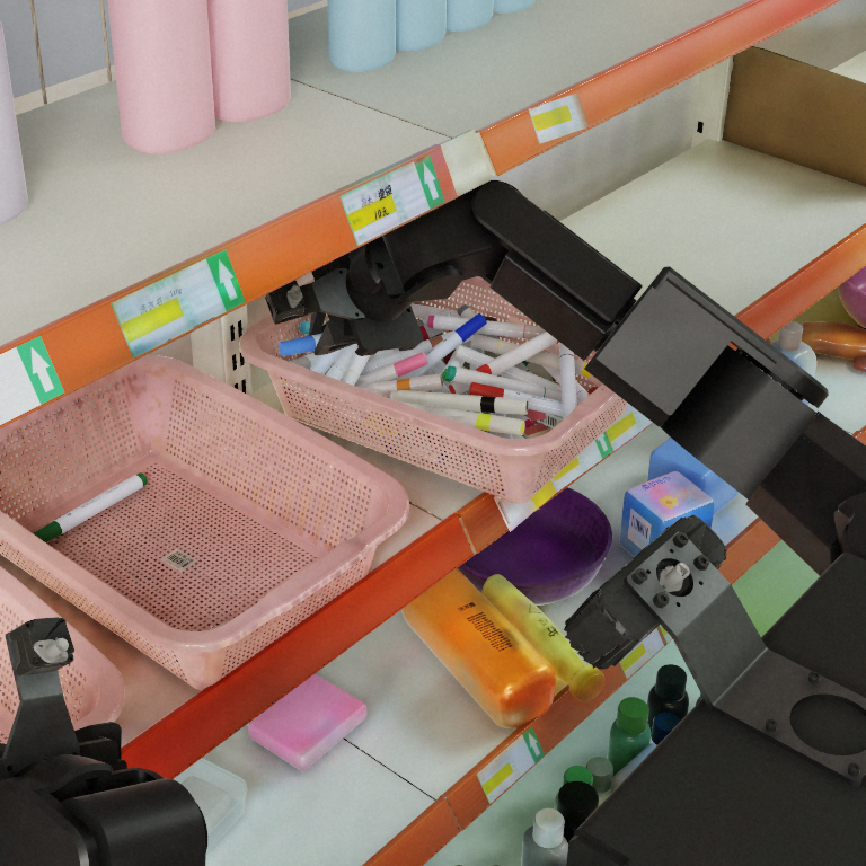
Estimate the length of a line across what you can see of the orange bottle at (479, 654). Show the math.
True span ≈ 8.7 cm
Edge pixels: (454, 677), (512, 625)
Span in pixels = √((512 − 454)² + (677 − 625)²) = 78 px
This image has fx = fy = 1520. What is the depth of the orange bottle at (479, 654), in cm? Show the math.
Distance from the camera = focal length × true span ÷ span in pixels = 1520 × 8.7 ÷ 78 = 169.5 cm
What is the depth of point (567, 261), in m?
1.200
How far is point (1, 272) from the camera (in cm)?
98.1
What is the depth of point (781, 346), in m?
2.012
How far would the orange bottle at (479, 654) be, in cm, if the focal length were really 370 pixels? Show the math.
Distance from the camera = focal length × true span ÷ span in pixels = 370 × 8.7 ÷ 78 = 41.3 cm
